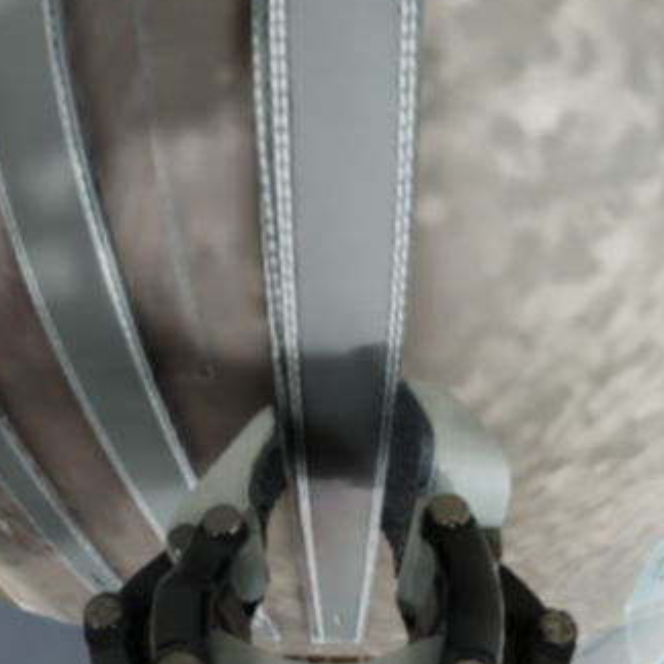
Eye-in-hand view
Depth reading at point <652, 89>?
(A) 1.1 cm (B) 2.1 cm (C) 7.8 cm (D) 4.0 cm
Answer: C
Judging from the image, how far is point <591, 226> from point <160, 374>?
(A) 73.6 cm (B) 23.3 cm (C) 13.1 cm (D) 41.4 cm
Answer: C
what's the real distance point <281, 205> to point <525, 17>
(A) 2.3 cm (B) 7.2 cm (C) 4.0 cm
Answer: B
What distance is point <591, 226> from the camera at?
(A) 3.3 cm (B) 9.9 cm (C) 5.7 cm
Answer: B
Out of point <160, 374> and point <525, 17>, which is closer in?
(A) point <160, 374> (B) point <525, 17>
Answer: B
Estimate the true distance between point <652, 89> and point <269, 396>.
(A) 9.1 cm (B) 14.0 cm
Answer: B
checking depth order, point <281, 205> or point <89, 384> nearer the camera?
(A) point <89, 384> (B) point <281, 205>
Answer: B
